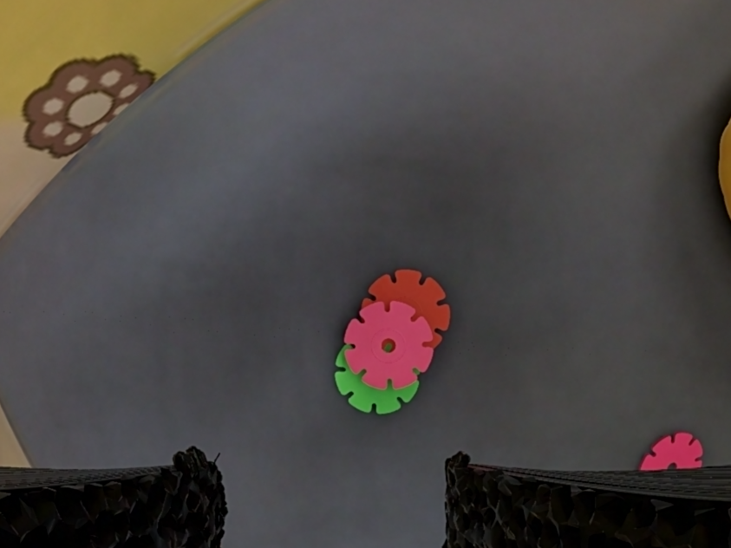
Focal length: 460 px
- Give an estimate of the distance between pixel (691, 389) and the red snowflake block seen at (439, 319). I need it in centimetres. Format: JSON
- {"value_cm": 11.7}
- what is distance of the pink snowflake block seen at (406, 330) to the camera
I need it in centimetres. Format: JSON
- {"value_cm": 16.9}
- In three-dimensional space, how far apart are the pink snowflake block seen at (406, 330) and pixel (701, 161), in centimetres? Format: JSON
- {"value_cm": 14.4}
- Assess if pixel (453, 457) is at a larger distance from the camera than pixel (666, 35). Format: JSON
- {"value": false}
- how far away is the red snowflake block seen at (439, 319) from the camera in this shot
I need it in centimetres. Format: JSON
- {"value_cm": 17.1}
- Of pixel (691, 389) and pixel (706, 492), which has the smaller depth? Format: JSON
- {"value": "pixel (706, 492)"}
- What's the range from the camera to pixel (701, 161), in centimetres? Format: JSON
- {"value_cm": 15.4}
